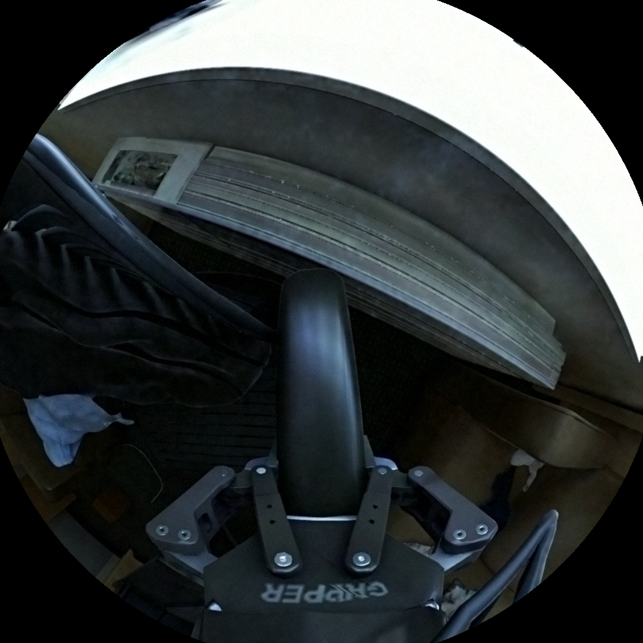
Is the black office chair at x=321, y=462 farther from the camera than the light blue shirt at x=78, y=412? Return a boolean.
False
Can you tell how far the spot at pixel x=340, y=383 is from the camera? Say it as you would aloud.
Thirteen centimetres
What's the extra depth of the spot at pixel x=151, y=406 beyond the spot at pixel x=176, y=117? Say it as you would aloud.
Twenty-three centimetres
